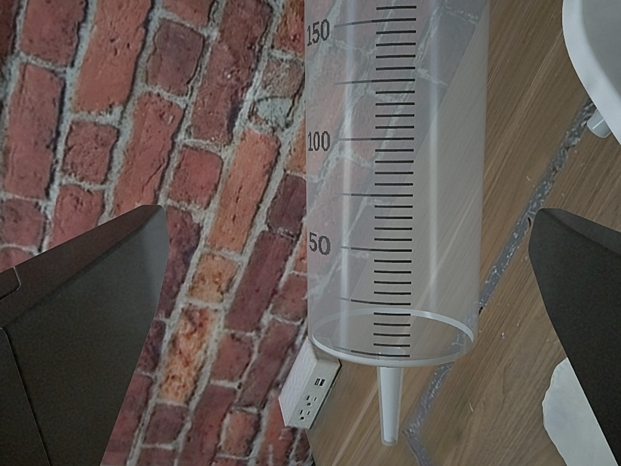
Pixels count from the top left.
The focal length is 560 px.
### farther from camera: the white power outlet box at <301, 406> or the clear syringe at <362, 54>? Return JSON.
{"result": "white power outlet box"}

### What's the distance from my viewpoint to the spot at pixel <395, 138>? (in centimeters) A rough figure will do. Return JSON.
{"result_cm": 13}

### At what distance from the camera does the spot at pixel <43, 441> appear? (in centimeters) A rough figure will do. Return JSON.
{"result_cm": 7}

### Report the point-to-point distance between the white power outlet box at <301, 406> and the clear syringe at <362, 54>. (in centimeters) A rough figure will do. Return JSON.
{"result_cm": 83}

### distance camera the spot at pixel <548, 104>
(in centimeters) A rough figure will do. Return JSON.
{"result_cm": 60}

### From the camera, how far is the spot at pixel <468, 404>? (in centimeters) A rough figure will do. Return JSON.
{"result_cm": 61}

